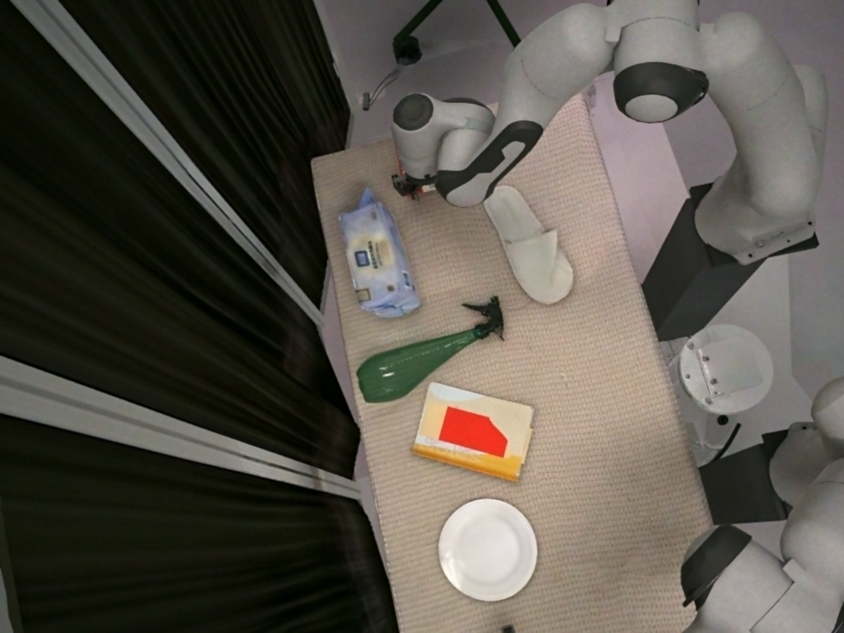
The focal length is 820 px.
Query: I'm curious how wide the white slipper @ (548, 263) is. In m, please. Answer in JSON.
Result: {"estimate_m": 0.11}
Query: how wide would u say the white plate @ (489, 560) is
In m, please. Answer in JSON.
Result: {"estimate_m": 0.18}
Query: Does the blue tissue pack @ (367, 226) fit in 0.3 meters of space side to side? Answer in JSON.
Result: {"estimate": true}
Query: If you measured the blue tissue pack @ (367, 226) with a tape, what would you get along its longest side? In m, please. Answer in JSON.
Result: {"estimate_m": 0.23}
